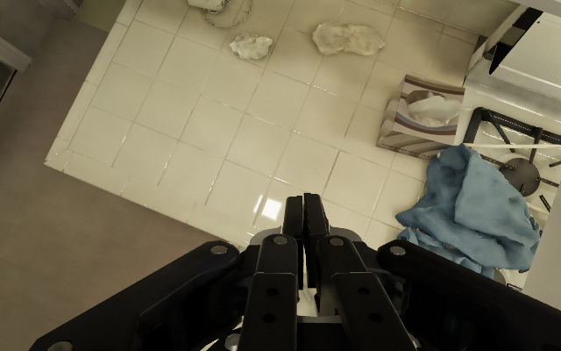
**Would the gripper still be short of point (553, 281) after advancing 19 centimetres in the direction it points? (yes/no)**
No.

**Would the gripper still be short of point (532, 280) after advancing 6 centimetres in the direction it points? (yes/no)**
Yes.

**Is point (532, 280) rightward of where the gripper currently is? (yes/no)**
Yes.

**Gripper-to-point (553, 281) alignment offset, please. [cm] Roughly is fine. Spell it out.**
Right nineteen centimetres / down ten centimetres.

